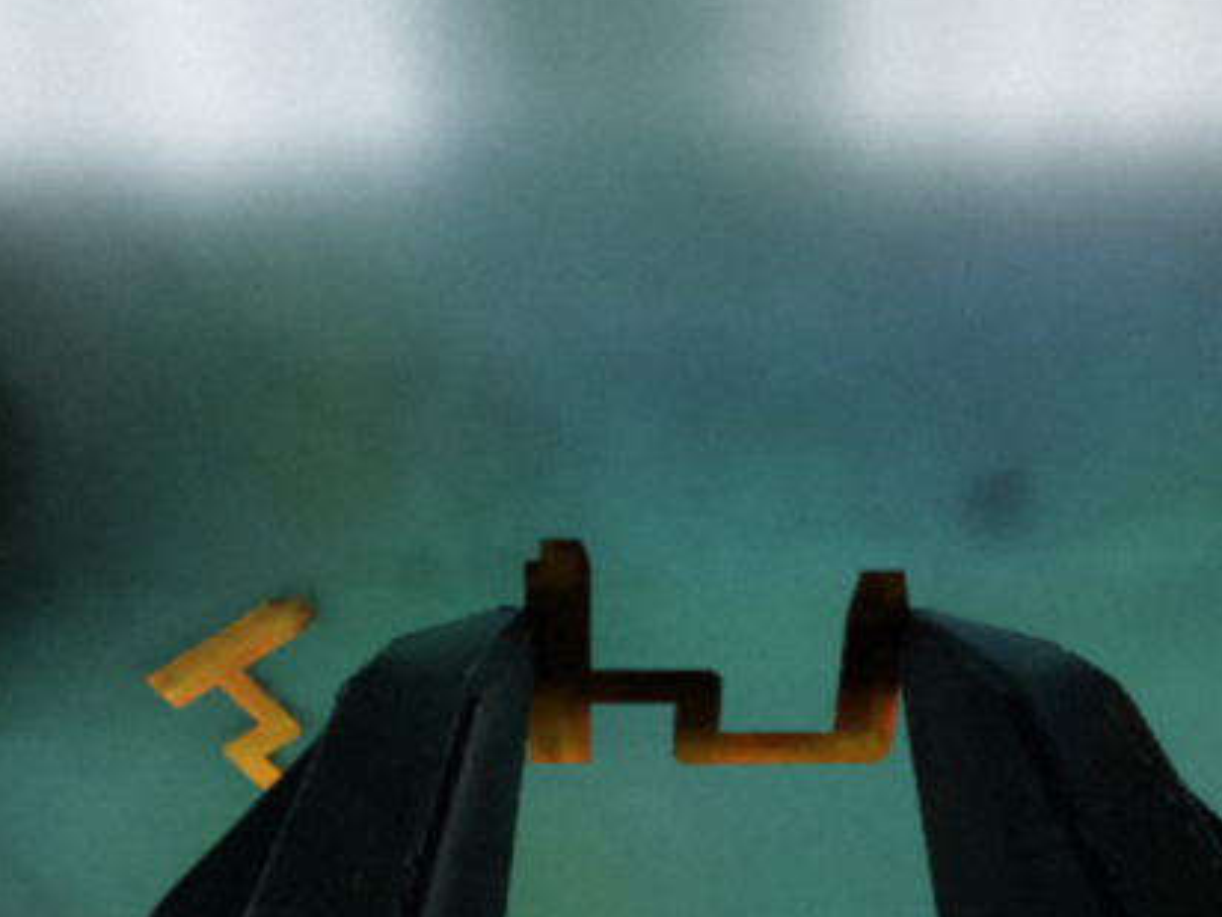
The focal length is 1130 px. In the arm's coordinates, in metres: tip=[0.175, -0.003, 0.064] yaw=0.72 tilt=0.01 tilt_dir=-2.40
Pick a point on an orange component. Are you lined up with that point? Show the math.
Orange component: at (182, 681)
Going straight down, the gripper lands at: (707, 458)
Offset right in the picture ≈ -0.066 m
Offset up in the picture ≈ -0.033 m
Picture right, in the arm's axes = (cos(yaw), sin(yaw)) = (cos(0.72), sin(0.72)) = (0.752, 0.659)
Picture up, in the arm's axes = (-sin(yaw), cos(yaw)) = (-0.659, 0.752)
Move = offset right * picture right + offset up * picture up = -0.066 * (0.752, 0.659) + (-0.033) * (-0.659, 0.752) = (-0.028, -0.068) m
Target = tip + move = (0.175, -0.003) + (-0.028, -0.068) = (0.147, -0.071) m
Distance to move = sqrt((-0.028)^2 + (-0.068)^2) = 0.074 m
Lined up (within 0.02 m)? 0.074 >= 0.02, so no
